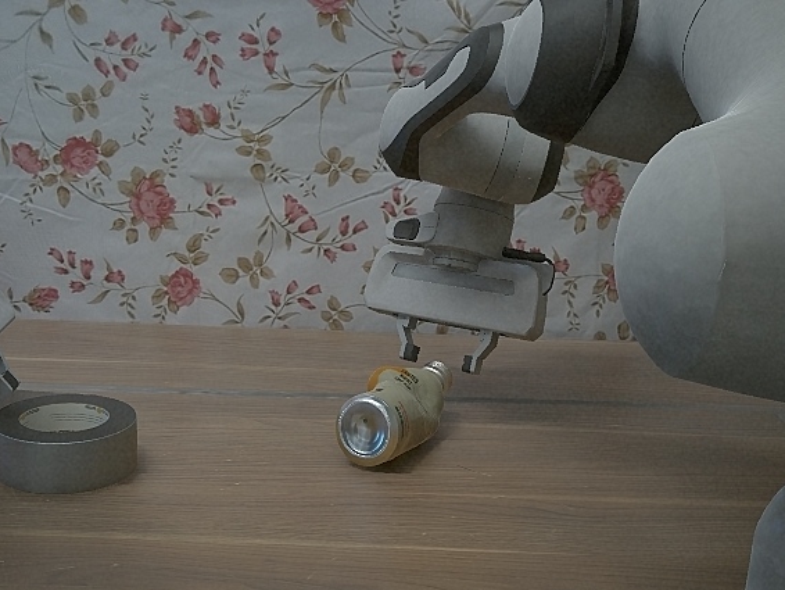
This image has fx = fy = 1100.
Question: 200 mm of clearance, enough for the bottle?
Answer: Yep.

